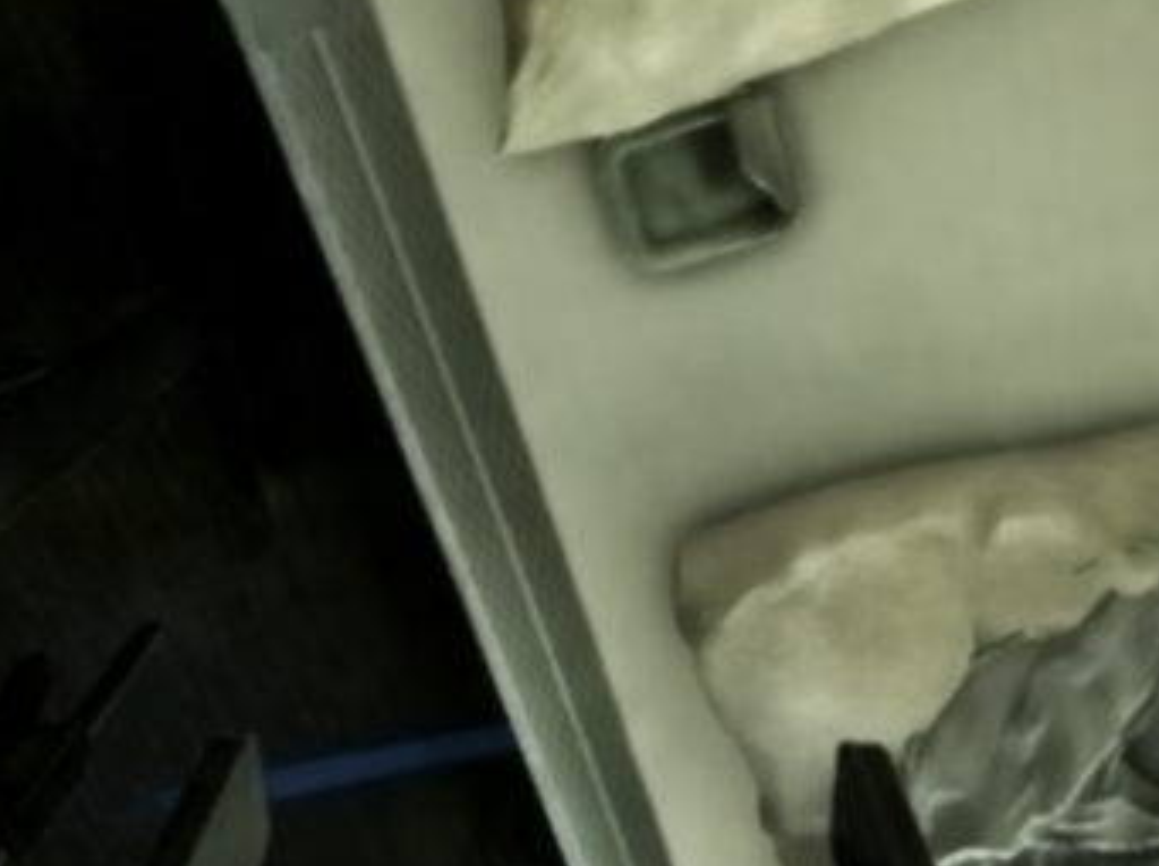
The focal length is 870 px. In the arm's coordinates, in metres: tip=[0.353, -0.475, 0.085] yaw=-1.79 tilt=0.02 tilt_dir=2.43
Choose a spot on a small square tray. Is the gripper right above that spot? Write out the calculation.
Small square tray: at (674, 178)
Where the gripper would land: (558, 389)
Offset right in the picture ≈ 0.033 m
Offset up in the picture ≈ 0.067 m
Picture right, in the arm's axes = (cos(yaw), sin(yaw)) = (cos(-1.79), sin(-1.79)) = (-0.217, -0.976)
Picture up, in the arm's axes = (-sin(yaw), cos(yaw)) = (0.976, -0.217)
Move = offset right · picture right + offset up · picture up = 0.033 · (-0.217, -0.976) + 0.067 · (0.976, -0.217) = (0.058, -0.047) m
Goal = tip + move = (0.353, -0.475) + (0.058, -0.047) = (0.411, -0.522) m
Distance to move = √(0.058² + (-0.047)²) = 0.075 m
Lined up (within 0.02 m)? 0.075 ≥ 0.02, so no
